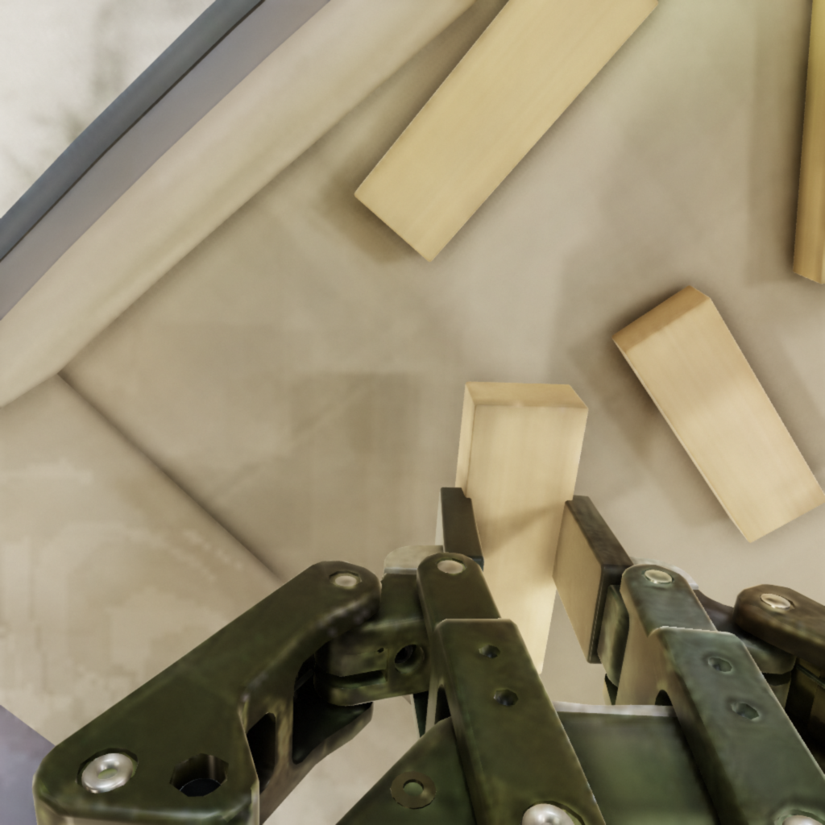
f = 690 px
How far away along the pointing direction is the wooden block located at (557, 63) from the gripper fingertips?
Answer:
around 0.8 inches
